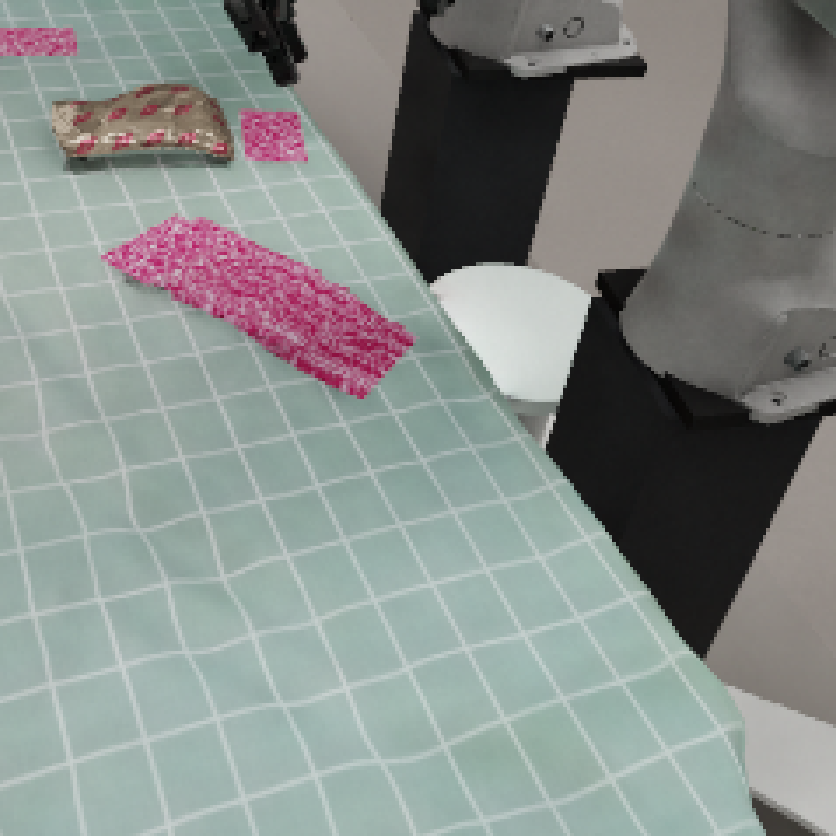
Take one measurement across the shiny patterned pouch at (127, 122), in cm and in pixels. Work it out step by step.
Real size ~ 15.0 cm
Endpoints: (53, 122), (227, 122)
Apparent size = 227 - 53 = 174 px
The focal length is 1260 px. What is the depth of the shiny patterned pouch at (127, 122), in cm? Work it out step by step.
Distance from the camera = focal length * real size / apparent size = 1260 * 15.0 / 174 = 108.6 cm
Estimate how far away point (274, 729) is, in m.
0.68
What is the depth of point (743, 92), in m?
0.83
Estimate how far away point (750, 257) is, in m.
0.88
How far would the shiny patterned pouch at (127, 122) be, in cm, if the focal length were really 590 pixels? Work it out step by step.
Distance from the camera = focal length * real size / apparent size = 590 * 15.0 / 174 = 50.9 cm
